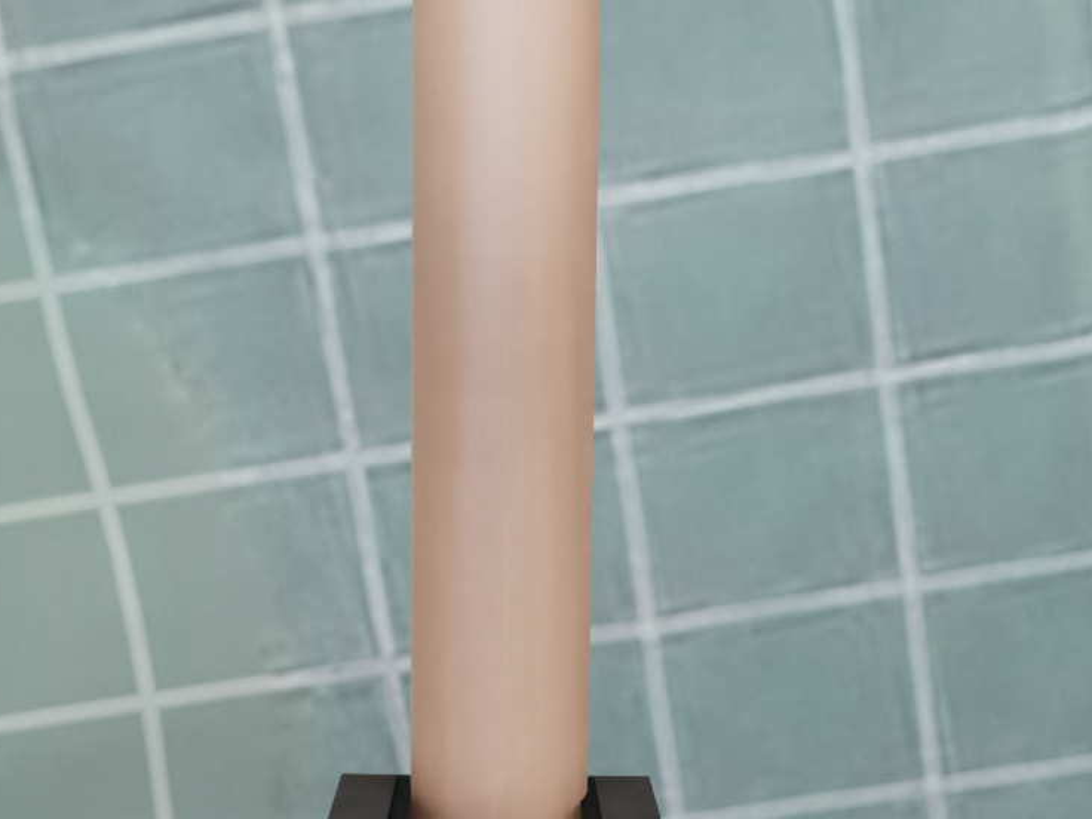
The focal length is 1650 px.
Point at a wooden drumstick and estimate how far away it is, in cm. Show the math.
Pixel: (472, 270)
Endpoints: (411, 391), (594, 392)
Size in pixels = √((594 − 411)² + (392 − 391)²) = 183 px
Actual size ≈ 1.6 cm
Distance from the camera = focal length × actual size / size in pixels = 1650 × 1.6 / 183 = 14.4 cm
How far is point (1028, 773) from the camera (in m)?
0.307
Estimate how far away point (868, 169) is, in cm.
28.6
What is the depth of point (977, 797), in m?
0.308
